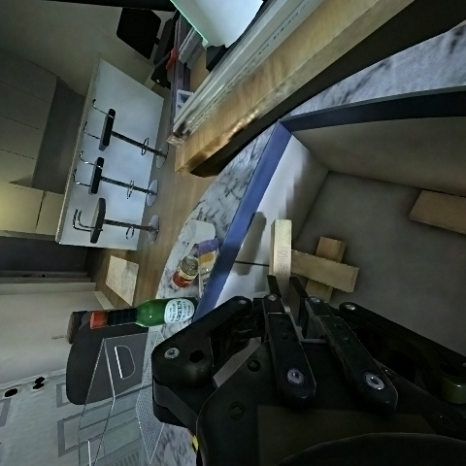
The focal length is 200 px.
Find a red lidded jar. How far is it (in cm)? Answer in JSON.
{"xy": [189, 273], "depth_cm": 40.2}
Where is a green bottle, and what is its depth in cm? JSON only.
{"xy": [146, 315], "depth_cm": 34.2}
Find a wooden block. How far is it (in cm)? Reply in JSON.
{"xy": [283, 260], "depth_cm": 16.2}
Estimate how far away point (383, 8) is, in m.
0.200
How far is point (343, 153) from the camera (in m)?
0.193
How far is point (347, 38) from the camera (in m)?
0.224
